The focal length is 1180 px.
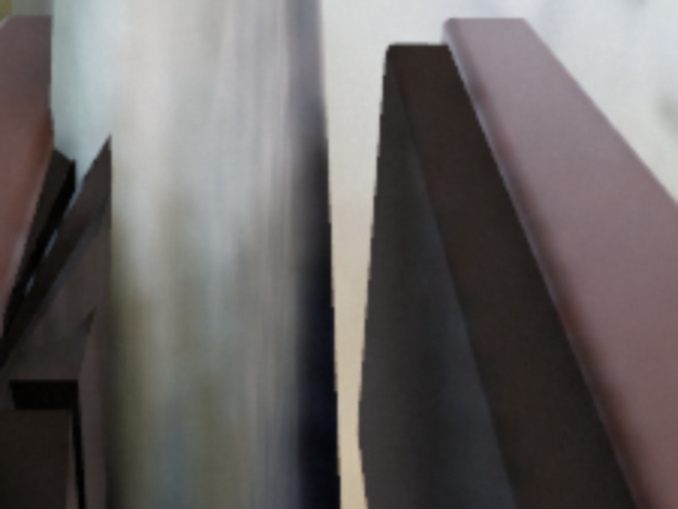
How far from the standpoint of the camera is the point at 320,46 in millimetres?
55

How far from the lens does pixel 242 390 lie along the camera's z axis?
47mm

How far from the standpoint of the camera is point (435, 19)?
0.832ft

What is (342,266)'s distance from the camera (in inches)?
8.86

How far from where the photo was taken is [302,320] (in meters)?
0.049

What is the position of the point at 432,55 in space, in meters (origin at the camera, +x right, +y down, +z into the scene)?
(0.004, -0.010, 0.057)

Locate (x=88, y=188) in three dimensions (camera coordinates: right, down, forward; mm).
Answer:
(-9, -3, 44)

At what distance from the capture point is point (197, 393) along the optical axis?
4.6 cm

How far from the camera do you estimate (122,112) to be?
47mm

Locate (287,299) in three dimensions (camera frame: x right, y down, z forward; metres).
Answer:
(-0.002, 0.002, 0.049)

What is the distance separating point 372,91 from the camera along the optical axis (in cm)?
24.0

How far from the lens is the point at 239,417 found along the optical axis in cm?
4.7

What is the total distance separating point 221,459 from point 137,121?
0.014 metres
